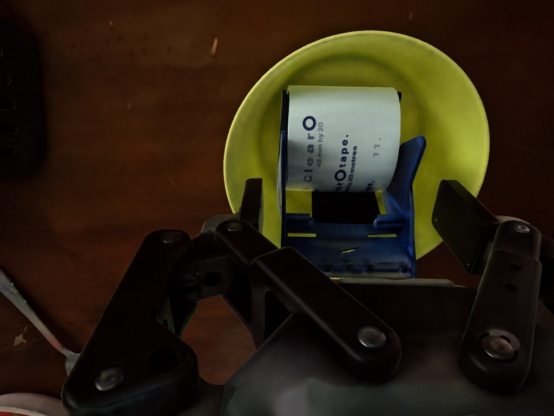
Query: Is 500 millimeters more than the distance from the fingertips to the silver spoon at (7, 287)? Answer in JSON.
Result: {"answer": true}
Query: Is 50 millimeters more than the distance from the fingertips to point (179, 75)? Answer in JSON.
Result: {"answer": false}
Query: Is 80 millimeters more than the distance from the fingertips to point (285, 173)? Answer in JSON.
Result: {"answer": true}
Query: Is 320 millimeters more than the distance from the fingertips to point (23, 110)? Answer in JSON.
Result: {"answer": true}
